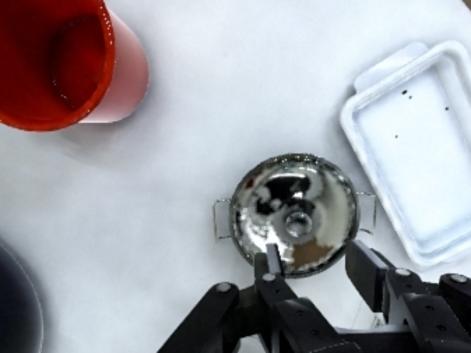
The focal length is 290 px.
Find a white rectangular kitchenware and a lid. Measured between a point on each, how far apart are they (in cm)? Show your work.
White rectangular kitchenware: pixel (422, 106), depth: about 23.4 cm
Lid: pixel (305, 194), depth: about 20.7 cm
Gap in the image plane: about 12.4 cm
Depth gap = 23.4 - 20.7 = 2.7 cm
Total distance = sqrt(gap in the image plane^2 + depth gap^2) = sqrt(12.4^2 + 2.7^2) = 12.7 cm
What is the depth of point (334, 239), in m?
0.218
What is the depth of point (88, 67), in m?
0.224
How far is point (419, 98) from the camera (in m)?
0.232
